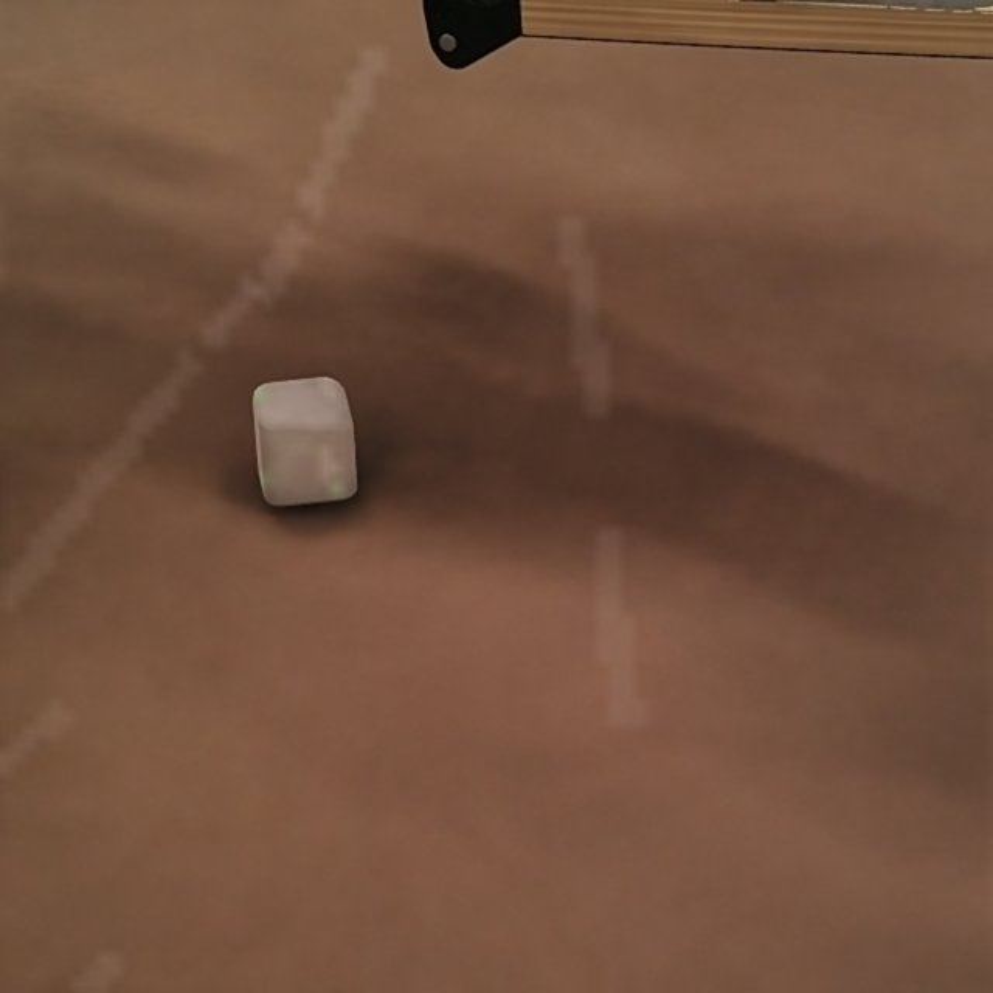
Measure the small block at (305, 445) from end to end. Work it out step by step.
Actual span: about 3.3 cm
Edge pixels: (300, 380), (310, 504)
Span in pixels = sqrt((310 - 300)^2 + (504 - 380)^2) = 124 px
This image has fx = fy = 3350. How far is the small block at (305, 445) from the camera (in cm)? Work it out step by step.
Depth = focal length * actual span / span in pixels = 3350 * 3.3 / 124 = 89.2 cm
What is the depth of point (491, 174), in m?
1.084
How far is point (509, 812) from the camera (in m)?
0.760
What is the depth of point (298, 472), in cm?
88.3
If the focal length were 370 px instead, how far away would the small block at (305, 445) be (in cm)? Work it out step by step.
Depth = focal length * actual span / span in pixels = 370 * 3.3 / 124 = 9.8 cm
